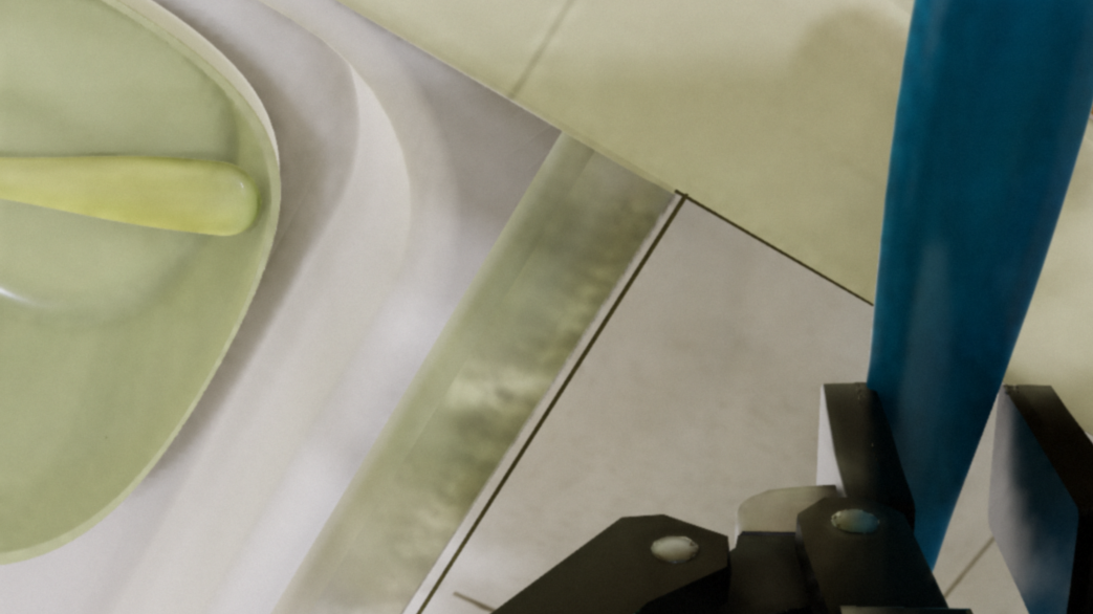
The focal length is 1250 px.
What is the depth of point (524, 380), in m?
0.268
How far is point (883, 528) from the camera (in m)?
0.125
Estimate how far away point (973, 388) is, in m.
0.163
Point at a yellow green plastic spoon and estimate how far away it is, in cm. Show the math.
Position in the image: (108, 183)
Edge pixels: (126, 223), (133, 156)
Size in pixels = √((133 - 126)² + (223 - 156)²) = 67 px
True size ≈ 2.0 cm
Depth = focal length · true size / size in pixels = 1250 · 2.0 / 67 = 37.3 cm
